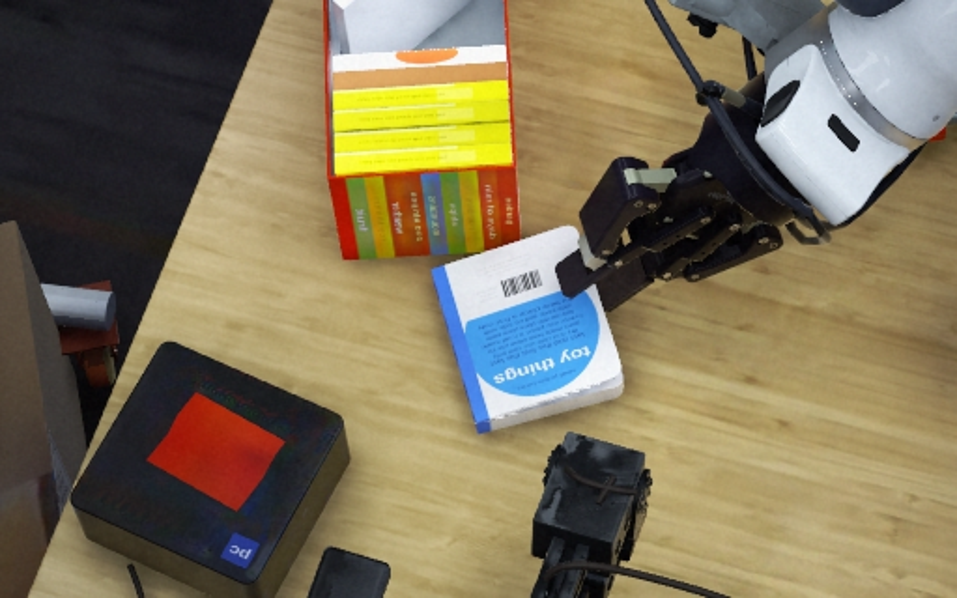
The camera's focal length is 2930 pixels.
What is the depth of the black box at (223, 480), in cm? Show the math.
Physical span ≈ 12.4 cm
Opposite edges: (110, 429), (315, 523)
Span in the image = √((315 - 110)² + (523 - 429)²) = 226 px
Distance = focal length · physical span / span in the image = 2930 · 12.4 / 226 = 160.8 cm
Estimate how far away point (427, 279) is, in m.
1.701
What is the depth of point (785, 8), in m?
1.579
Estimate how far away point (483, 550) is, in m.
1.621
